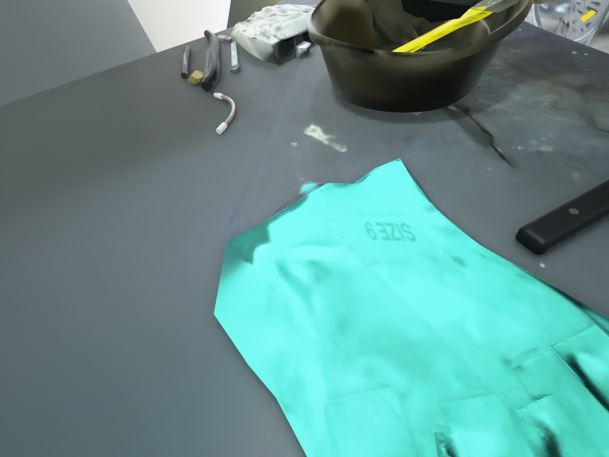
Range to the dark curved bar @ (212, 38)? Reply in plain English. I'd estimate 47.8 centimetres.
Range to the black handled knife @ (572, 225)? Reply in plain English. I'd estimate 15.0 centimetres.
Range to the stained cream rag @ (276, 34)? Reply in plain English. I'd estimate 37.2 centimetres.
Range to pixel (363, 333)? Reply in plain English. I'd estimate 13.5 centimetres.
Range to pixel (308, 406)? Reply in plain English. I'd estimate 12.7 centimetres.
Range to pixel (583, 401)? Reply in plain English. I'd estimate 10.2 centimetres.
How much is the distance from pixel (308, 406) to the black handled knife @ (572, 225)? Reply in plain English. Roughly 16.4 centimetres in a straight line.
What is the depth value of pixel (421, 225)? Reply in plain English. Depth: 18.0 centimetres.
